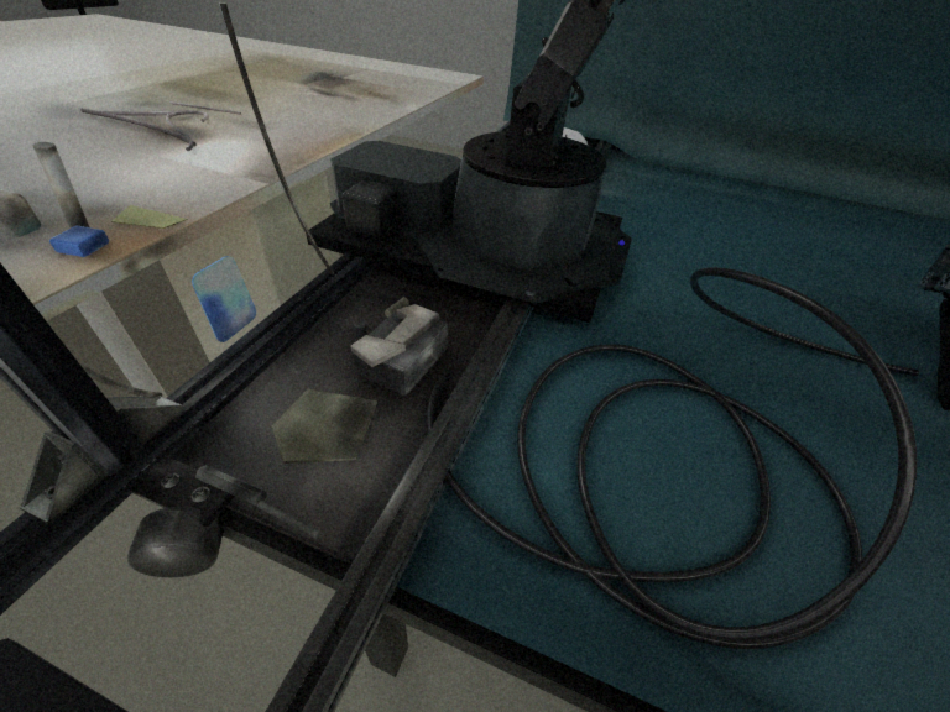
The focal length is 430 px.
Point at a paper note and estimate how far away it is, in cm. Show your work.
Pixel: (155, 221)
Edges: (121, 213), (181, 221)
Apparent size = sqrt((181 - 121)**2 + (221 - 213)**2) = 61 px
Real size ~ 7.2 cm
Depth = focal length * real size / apparent size = 430 * 7.2 / 61 = 50.8 cm
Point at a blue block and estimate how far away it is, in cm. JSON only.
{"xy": [90, 241], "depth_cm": 43.1}
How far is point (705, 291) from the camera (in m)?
0.426
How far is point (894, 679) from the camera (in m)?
0.198
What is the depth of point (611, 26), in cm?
61.9
